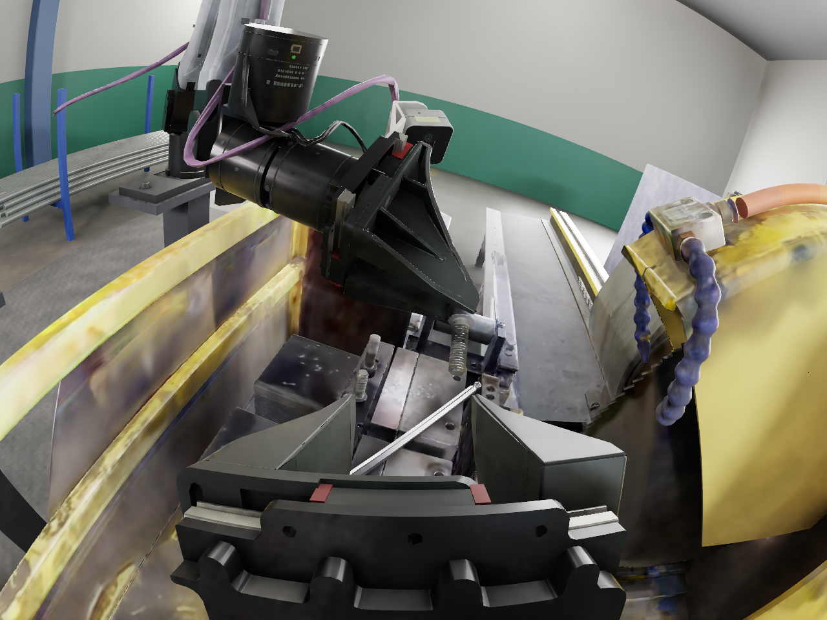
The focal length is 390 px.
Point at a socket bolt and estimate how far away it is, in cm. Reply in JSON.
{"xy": [459, 345], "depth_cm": 21.1}
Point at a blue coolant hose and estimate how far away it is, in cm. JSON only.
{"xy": [707, 283], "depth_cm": 15.3}
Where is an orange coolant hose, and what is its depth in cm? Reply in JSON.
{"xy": [750, 208], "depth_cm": 16.9}
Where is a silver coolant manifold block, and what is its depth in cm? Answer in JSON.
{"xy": [706, 225], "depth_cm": 17.2}
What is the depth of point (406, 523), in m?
0.05
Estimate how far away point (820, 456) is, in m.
0.20
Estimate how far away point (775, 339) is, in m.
0.16
